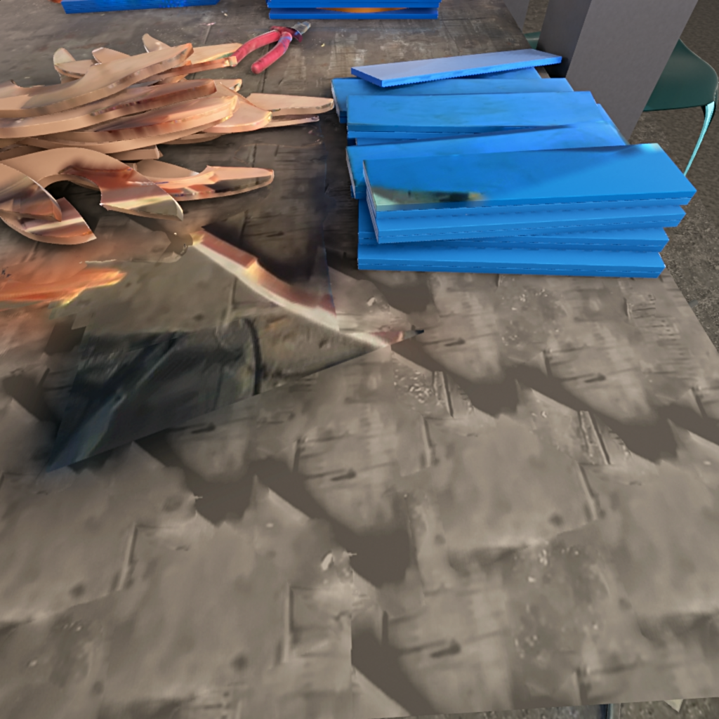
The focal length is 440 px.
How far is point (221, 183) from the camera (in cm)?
48.2
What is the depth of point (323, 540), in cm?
29.5
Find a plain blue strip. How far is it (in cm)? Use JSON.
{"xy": [366, 107], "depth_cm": 51.4}
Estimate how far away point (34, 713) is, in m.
0.247
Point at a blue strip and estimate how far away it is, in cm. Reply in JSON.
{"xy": [342, 10], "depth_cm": 77.0}
